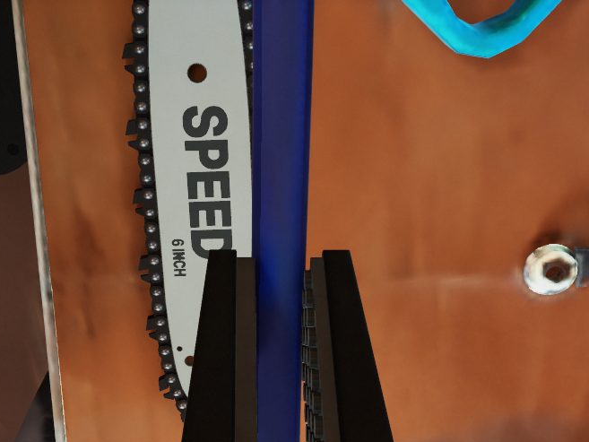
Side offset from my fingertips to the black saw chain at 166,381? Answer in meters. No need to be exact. With respect to the gripper tips, the lateral displacement of the black saw chain at 166,381 is 0.04 metres to the left.
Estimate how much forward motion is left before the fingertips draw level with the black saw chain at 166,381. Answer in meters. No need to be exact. For the fingertips to be even with the black saw chain at 166,381, the arm must advance 0.09 metres.
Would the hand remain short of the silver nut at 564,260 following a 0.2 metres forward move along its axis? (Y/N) N
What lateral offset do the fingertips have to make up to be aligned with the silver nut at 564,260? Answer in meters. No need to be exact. The left-right offset of the silver nut at 564,260 with respect to the end effector is 0.11 metres to the right.
